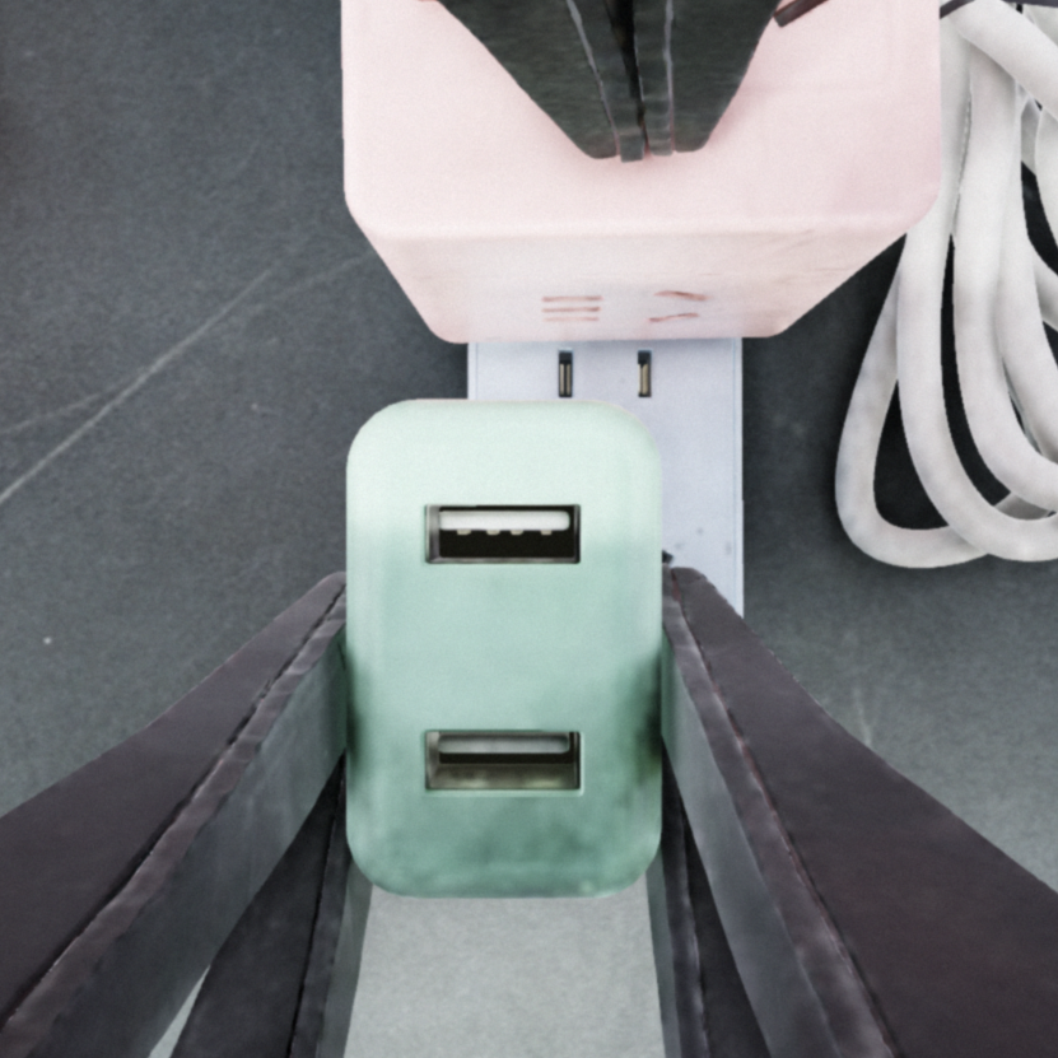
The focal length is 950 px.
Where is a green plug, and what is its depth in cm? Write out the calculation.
Pixel: (492, 763)
Opposite edges: (504, 400), (504, 898)
Apparent size = 898 − 400 = 498 px
Real size ≈ 4.0 cm
Distance = focal length × real size ÷ apparent size = 950 × 4.0 ÷ 498 = 7.6 cm
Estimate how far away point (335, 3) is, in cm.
18.3
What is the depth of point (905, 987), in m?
0.042
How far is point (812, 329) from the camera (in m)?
0.180
